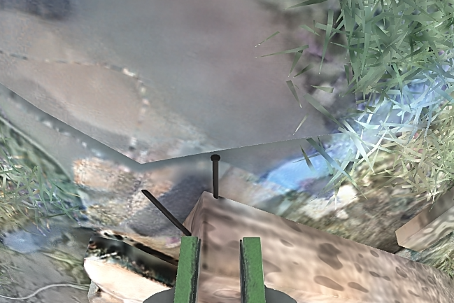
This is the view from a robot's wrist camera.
Point (198,205), left or right of the fingertips, and how much?

left 0.6 inches

What's the distance from the claw tips to point (222,231)?

1.5 inches

How far does the hand need to go straight ahead to be even with point (198,205)?

2.2 inches

